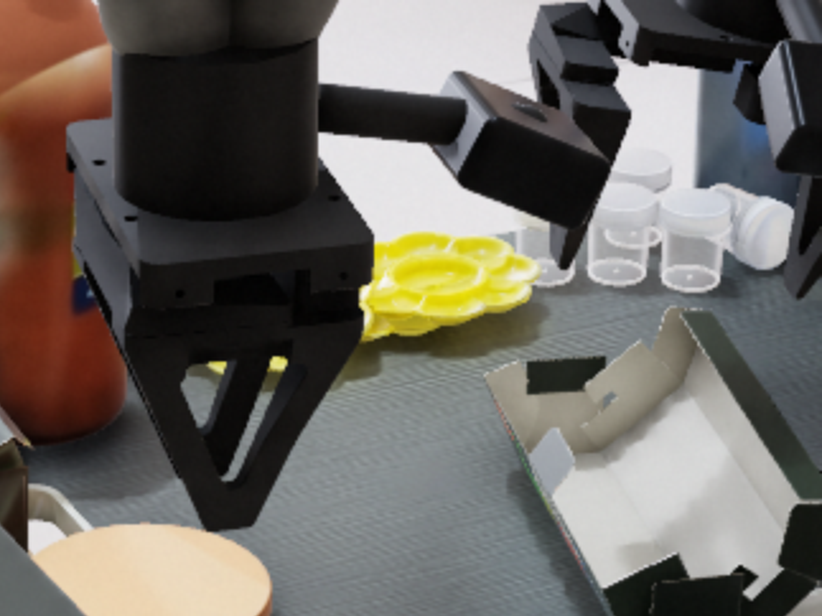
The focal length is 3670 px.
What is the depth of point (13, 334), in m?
1.38
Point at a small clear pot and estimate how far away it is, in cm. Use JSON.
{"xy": [627, 268], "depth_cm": 153.1}
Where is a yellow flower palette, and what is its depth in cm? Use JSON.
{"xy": [421, 278], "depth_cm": 152.0}
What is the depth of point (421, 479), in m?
1.39
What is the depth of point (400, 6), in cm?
252.8
